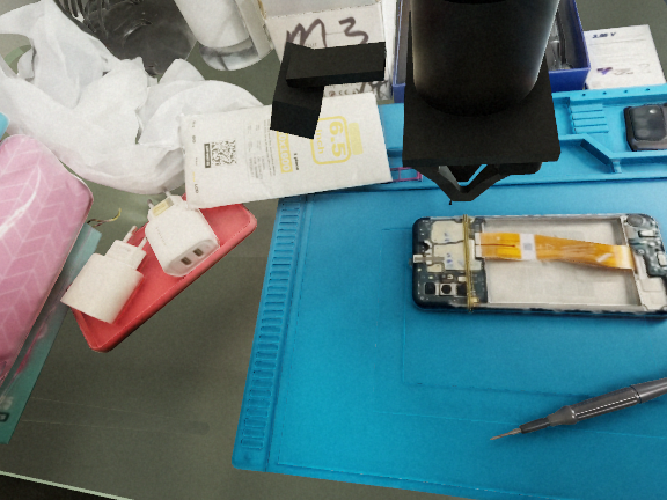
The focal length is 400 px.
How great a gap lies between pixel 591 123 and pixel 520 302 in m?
0.169

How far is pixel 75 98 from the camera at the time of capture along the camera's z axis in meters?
0.398

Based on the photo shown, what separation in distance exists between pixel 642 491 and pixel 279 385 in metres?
0.221

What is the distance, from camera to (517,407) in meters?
0.252

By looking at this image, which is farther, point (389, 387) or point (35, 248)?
point (35, 248)

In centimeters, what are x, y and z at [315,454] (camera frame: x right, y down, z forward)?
(-1.2, 13.4, 26.5)

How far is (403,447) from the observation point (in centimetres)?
25.6

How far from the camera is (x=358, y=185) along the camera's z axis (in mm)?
338

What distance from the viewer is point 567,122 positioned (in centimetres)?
33.5

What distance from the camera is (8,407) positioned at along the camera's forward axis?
318 millimetres

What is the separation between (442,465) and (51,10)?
1.697 feet

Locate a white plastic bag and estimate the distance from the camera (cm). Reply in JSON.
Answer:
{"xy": [82, 76], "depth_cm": 40.5}

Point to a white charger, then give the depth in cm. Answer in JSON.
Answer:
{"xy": [187, 243], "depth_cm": 32.5}

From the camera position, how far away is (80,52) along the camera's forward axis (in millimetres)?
414

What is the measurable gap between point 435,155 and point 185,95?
286 millimetres

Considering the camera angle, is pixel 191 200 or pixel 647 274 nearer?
pixel 647 274

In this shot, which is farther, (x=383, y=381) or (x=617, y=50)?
(x=617, y=50)

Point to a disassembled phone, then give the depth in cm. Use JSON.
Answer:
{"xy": [525, 264], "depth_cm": 28.8}

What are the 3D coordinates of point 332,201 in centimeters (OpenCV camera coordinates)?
(0.0, -4.2, 35.2)

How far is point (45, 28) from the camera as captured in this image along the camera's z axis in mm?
387
